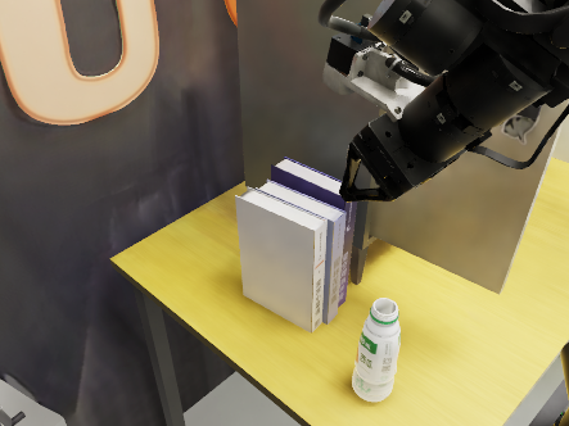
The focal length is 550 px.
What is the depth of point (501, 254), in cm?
84.5
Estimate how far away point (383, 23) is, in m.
0.37
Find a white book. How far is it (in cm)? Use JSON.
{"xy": [276, 280], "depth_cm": 100.4}
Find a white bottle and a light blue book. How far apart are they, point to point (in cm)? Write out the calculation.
White bottle: pixel (379, 362), depth ≈ 83.4 cm
Light blue book: pixel (332, 229), depth ≈ 88.8 cm
Gap in the image plane ≈ 21.4 cm
Depth gap = 88.8 − 83.4 = 5.4 cm
Total distance = √(gap in the image plane² + depth gap²) = √(21.4² + 5.4²) = 22.1 cm
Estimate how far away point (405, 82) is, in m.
0.47
